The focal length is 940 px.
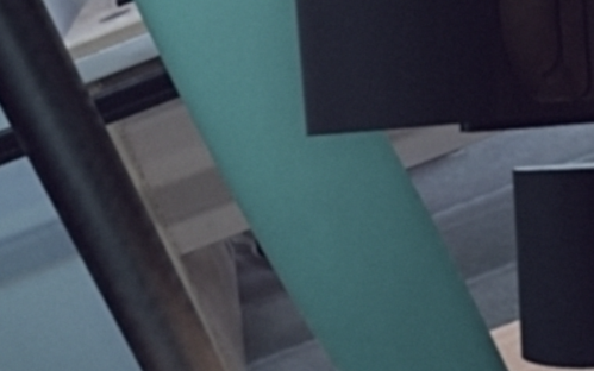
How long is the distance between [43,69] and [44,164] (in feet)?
0.07

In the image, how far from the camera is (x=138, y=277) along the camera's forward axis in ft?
0.69

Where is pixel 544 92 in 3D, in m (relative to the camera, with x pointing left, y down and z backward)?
(-0.013, -0.005, -0.050)

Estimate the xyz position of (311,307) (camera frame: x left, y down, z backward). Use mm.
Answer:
(-1, 12, -89)

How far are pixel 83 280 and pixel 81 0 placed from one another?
0.56 meters

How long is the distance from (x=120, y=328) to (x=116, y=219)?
0.03 meters

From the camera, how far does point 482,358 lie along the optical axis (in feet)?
0.30

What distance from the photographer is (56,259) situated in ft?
5.29

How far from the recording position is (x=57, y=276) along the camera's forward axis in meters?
1.62

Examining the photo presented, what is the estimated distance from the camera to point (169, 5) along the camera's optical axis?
8.8cm

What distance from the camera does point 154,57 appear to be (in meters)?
1.49

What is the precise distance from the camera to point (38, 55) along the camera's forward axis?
0.630ft

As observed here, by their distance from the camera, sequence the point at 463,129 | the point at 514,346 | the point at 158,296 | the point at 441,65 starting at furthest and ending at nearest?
the point at 514,346, the point at 158,296, the point at 463,129, the point at 441,65

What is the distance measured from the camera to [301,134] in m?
0.09

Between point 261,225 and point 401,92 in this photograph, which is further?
point 261,225

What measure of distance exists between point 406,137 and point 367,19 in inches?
61.11

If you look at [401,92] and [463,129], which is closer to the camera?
[401,92]
